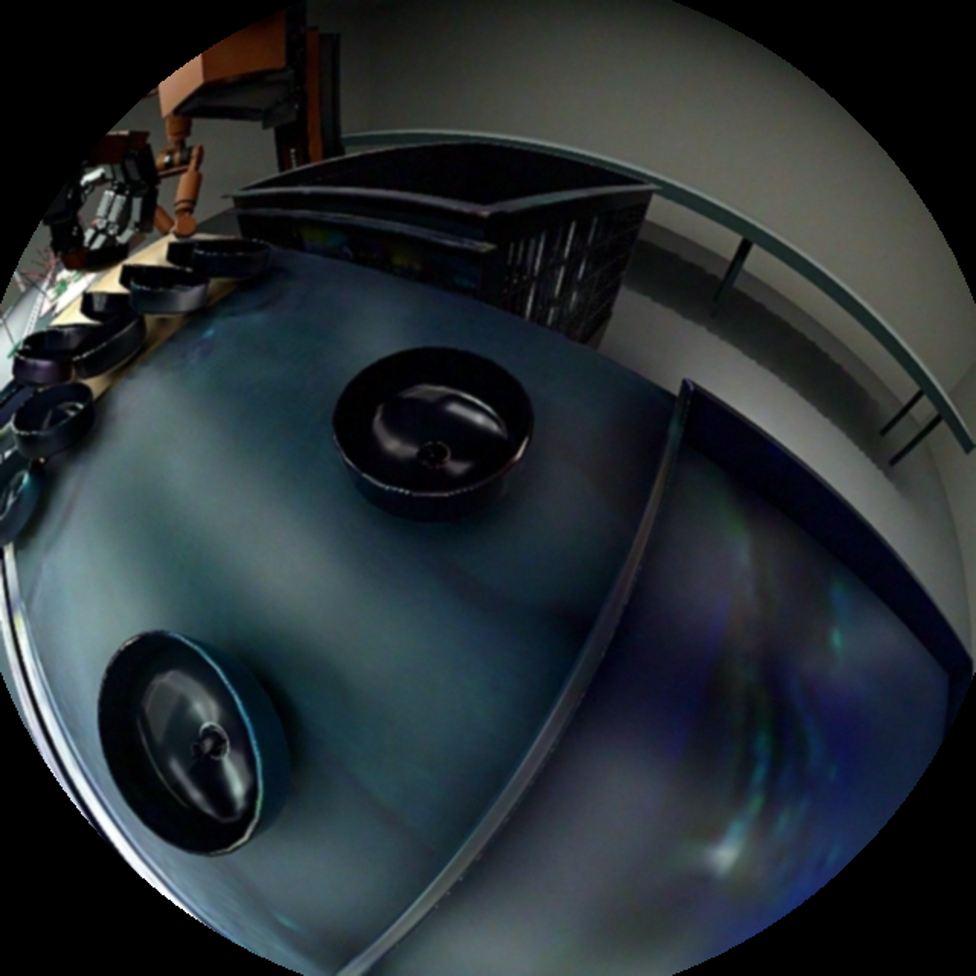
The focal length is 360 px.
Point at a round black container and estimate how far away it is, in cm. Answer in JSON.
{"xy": [412, 418], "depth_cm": 15.9}
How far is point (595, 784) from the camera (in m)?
0.09
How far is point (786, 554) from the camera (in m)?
0.14
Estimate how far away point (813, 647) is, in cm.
11.5
